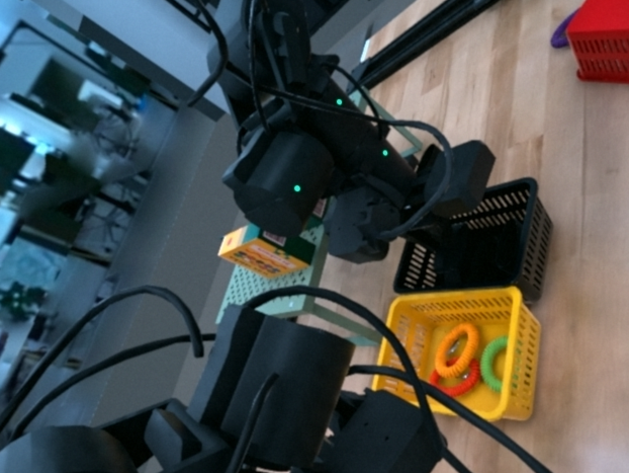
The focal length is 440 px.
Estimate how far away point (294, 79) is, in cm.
29.6
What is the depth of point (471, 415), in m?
0.20
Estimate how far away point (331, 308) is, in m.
0.67
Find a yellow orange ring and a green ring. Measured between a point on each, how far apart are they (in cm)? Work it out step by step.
Yellow orange ring: at (444, 346), depth ≈ 45.4 cm
Green ring: at (489, 383), depth ≈ 40.4 cm
Difference across the image ≈ 4.1 cm
Depth difference = 45.4 − 40.4 = 5.0 cm
Total distance = √(difference across the image² + depth difference²) = √(4.1² + 5.0²) = 6.5 cm
